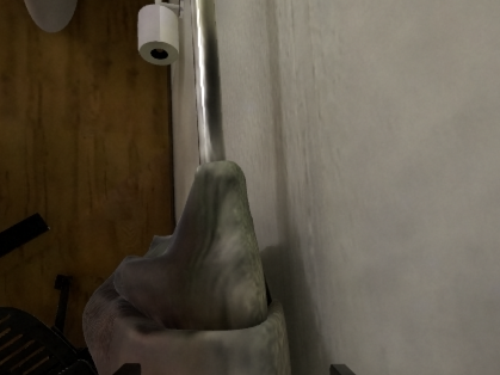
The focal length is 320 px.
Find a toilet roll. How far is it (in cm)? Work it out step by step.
Position in the image: (156, 23)
Edges: (138, 36), (177, 34)
Size in pixels = √((177 - 138)² + (36 - 34)²) = 39 px
Physical size ≈ 10.2 cm
Depth = focal length × physical size / size in pixels = 320 × 10.2 / 39 = 83.7 cm
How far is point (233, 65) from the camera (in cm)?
41.1
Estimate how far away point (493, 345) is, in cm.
10.9
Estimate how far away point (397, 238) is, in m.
0.149
